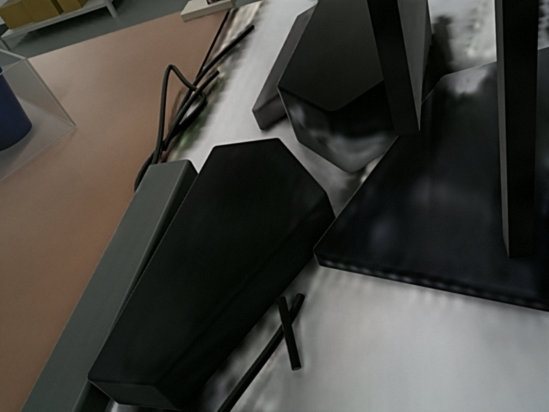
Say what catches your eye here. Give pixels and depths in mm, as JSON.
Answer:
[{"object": "black angular block", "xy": [227, 241], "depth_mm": 330}]

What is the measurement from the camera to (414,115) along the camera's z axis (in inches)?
11.16

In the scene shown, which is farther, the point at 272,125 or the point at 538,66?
the point at 272,125

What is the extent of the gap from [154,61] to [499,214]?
1.792 ft

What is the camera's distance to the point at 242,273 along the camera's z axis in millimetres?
305

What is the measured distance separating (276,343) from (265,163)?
14.2 cm

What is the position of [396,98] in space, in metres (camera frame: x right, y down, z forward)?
(0.069, -0.061, 0.277)

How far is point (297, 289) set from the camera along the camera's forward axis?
12.93 inches

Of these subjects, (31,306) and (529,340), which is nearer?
(529,340)

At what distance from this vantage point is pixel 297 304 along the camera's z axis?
12.29 inches

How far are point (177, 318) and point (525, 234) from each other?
7.94 inches

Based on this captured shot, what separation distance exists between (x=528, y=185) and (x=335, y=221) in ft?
0.433

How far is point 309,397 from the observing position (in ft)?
0.896

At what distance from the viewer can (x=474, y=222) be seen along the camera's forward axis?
11.76 inches

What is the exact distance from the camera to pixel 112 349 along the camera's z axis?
0.297 meters

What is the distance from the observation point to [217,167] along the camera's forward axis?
39.6cm

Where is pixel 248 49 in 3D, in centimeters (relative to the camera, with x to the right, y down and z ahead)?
(-3.4, -20.0, 62.5)

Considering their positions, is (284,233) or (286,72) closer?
(284,233)
